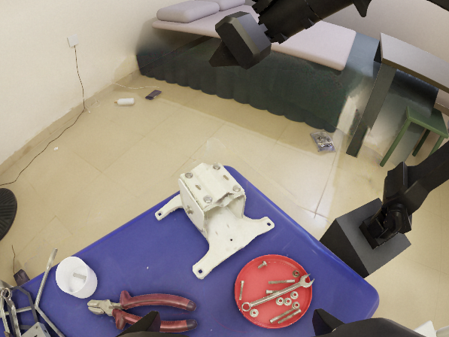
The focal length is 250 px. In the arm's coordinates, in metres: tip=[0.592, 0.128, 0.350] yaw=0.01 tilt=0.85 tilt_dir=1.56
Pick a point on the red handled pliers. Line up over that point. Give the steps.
Red handled pliers: at (155, 299)
Spot straight below the gripper: (228, 335)
Gap right in the image: about -0.116 m
Gap up in the image: about 0.053 m
Image right, in the arm's axes = (cos(yaw), sin(yaw)) = (cos(0.01), sin(0.01)) = (1.000, 0.010)
Image up, in the arm's axes = (-sin(yaw), cos(yaw)) = (-0.010, 1.000)
Move = gap right * image right + gap up * image up = -0.116 * (1.000, 0.010) + 0.053 * (-0.010, 1.000) = (-0.117, 0.052) m
New position = tip + move = (0.592, 0.128) + (-0.117, 0.052) = (0.475, 0.180) m
Distance to move = sqrt((-0.117)^2 + 0.052^2) = 0.128 m
Lined up before the move (within 0.02 m)? 0.128 >= 0.02, so no
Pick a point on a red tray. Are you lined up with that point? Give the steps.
Red tray: at (254, 283)
Spot straight below the gripper: (228, 335)
Gap right in the image: about 0.044 m
Gap up in the image: about 0.090 m
Image right, in the arm's axes = (cos(yaw), sin(yaw)) = (cos(0.01), sin(0.01)) = (1.000, 0.010)
Image up, in the arm's axes = (-sin(yaw), cos(yaw)) = (-0.010, 1.000)
Move = gap right * image right + gap up * image up = 0.044 * (1.000, 0.010) + 0.090 * (-0.010, 1.000) = (0.043, 0.090) m
New position = tip + move = (0.592, 0.128) + (0.043, 0.090) = (0.635, 0.218) m
Distance to move = sqrt(0.043^2 + 0.090^2) = 0.100 m
Lined up (within 0.02 m)? 0.100 >= 0.02, so no
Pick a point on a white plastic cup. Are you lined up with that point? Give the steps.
White plastic cup: at (62, 270)
Spot straight below the gripper: (228, 335)
Gap right in the image: about -0.293 m
Gap up in the image: about 0.070 m
Image right, in the arm's axes = (cos(yaw), sin(yaw)) = (cos(0.01), sin(0.01)) = (1.000, 0.010)
Image up, in the arm's axes = (-sin(yaw), cos(yaw)) = (-0.010, 1.000)
Move = gap right * image right + gap up * image up = -0.293 * (1.000, 0.010) + 0.070 * (-0.010, 1.000) = (-0.294, 0.067) m
New position = tip + move = (0.592, 0.128) + (-0.294, 0.067) = (0.298, 0.195) m
Distance to move = sqrt((-0.294)^2 + 0.067^2) = 0.302 m
Lined up (within 0.02 m)? 0.302 >= 0.02, so no
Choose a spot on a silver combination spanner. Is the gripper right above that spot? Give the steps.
Silver combination spanner: at (265, 299)
Spot straight below the gripper: (228, 335)
Gap right in the image: about 0.059 m
Gap up in the image: about 0.058 m
Image right, in the arm's axes = (cos(yaw), sin(yaw)) = (cos(0.01), sin(0.01)) = (1.000, 0.010)
Image up, in the arm's axes = (-sin(yaw), cos(yaw)) = (-0.010, 1.000)
Move = gap right * image right + gap up * image up = 0.059 * (1.000, 0.010) + 0.058 * (-0.010, 1.000) = (0.058, 0.059) m
New position = tip + move = (0.592, 0.128) + (0.058, 0.059) = (0.650, 0.187) m
Distance to move = sqrt(0.058^2 + 0.059^2) = 0.083 m
Lined up (within 0.02 m)? 0.083 >= 0.02, so no
